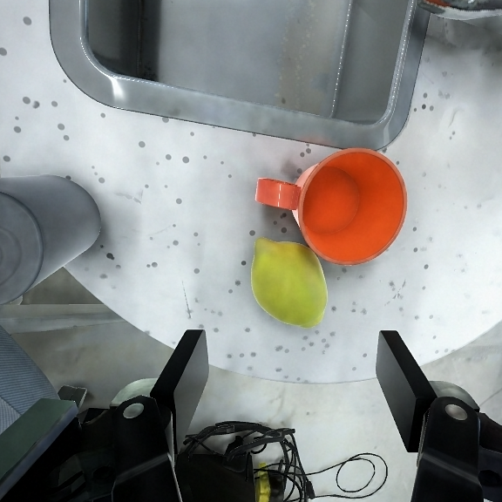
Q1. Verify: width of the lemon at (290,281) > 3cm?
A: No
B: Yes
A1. B

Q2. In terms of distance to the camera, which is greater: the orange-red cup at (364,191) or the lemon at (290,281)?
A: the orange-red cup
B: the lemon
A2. A

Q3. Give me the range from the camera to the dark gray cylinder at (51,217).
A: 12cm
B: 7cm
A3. A

